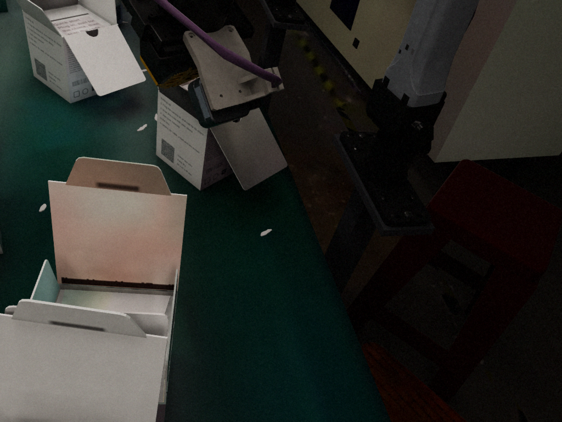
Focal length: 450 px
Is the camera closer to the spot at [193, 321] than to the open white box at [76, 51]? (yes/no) yes
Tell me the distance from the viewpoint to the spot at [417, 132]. approximately 55.3 cm
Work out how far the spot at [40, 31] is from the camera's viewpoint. approximately 60.4 cm
